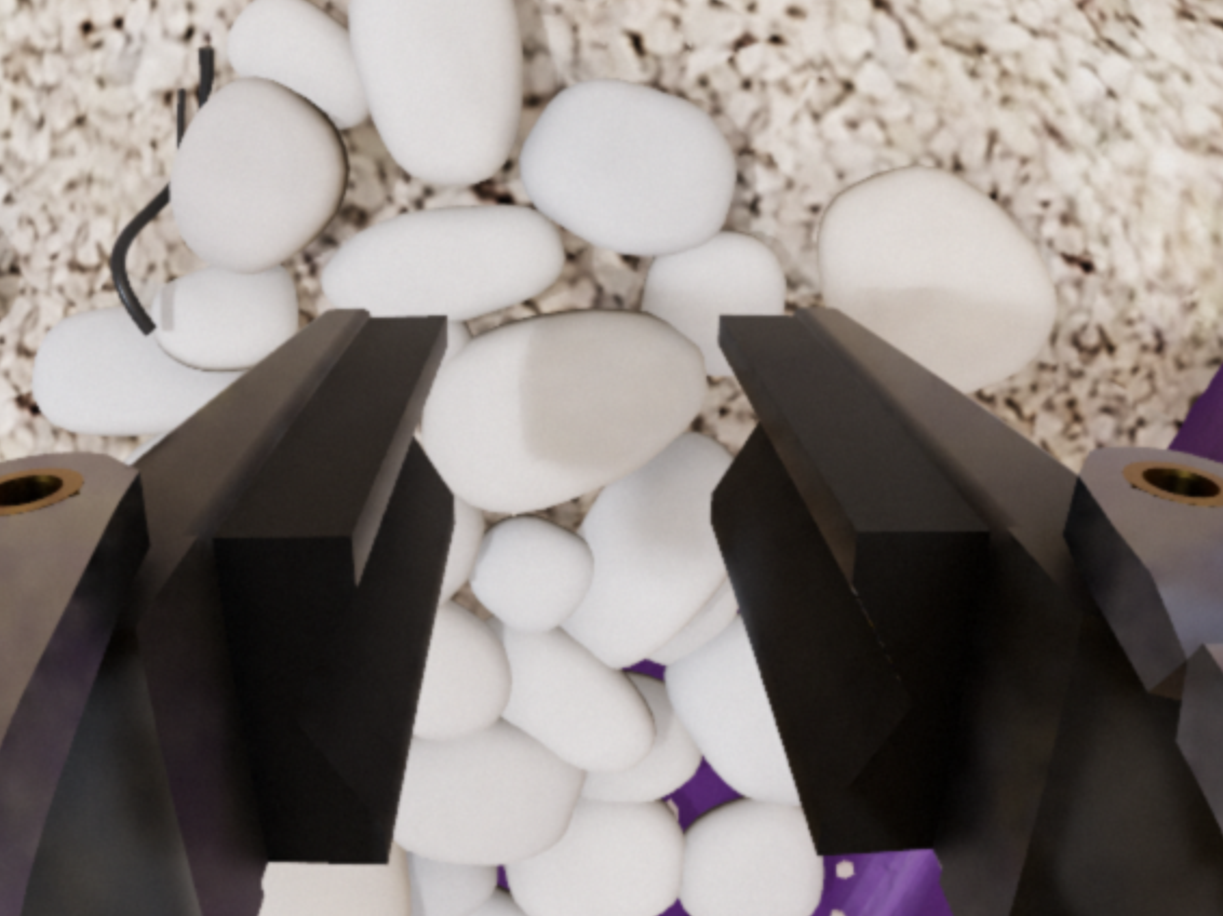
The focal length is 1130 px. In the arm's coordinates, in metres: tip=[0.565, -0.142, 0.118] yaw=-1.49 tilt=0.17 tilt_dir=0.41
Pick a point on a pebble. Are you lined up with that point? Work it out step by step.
Pebble: at (612, 182)
Spot straight below the gripper: (592, 383)
Gap right in the image ≈ 0.003 m
Gap up in the image ≈ 0.026 m
Image right, in the arm's axes = (cos(yaw), sin(yaw)) = (cos(-1.49), sin(-1.49)) = (0.081, -0.997)
Image up, in the arm's axes = (-sin(yaw), cos(yaw)) = (0.997, 0.081)
Move = gap right × image right + gap up × image up = 0.003 × (0.081, -0.997) + 0.026 × (0.997, 0.081) = (0.026, -0.001) m
Target = tip + move = (0.565, -0.142) + (0.026, -0.001) = (0.591, -0.143) m
Distance to move = √(0.026² + (-0.001)²) = 0.026 m
Lined up (within 0.02 m)? 0.026 ≥ 0.02, so no
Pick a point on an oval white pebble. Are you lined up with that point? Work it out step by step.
Oval white pebble: at (426, 55)
Spot straight below the gripper: (592, 383)
Gap right in the image ≈ -0.020 m
Gap up in the image ≈ 0.042 m
Image right, in the arm's axes = (cos(yaw), sin(yaw)) = (cos(-1.49), sin(-1.49)) = (0.081, -0.997)
Image up, in the arm's axes = (-sin(yaw), cos(yaw)) = (0.997, 0.081)
Move = gap right × image right + gap up × image up = -0.020 × (0.081, -0.997) + 0.042 × (0.997, 0.081) = (0.040, 0.023) m
Target = tip + move = (0.565, -0.142) + (0.040, 0.023) = (0.605, -0.119) m
Distance to move = √(0.040² + 0.023²) = 0.046 m
Lined up (within 0.02 m)? 0.046 ≥ 0.02, so no
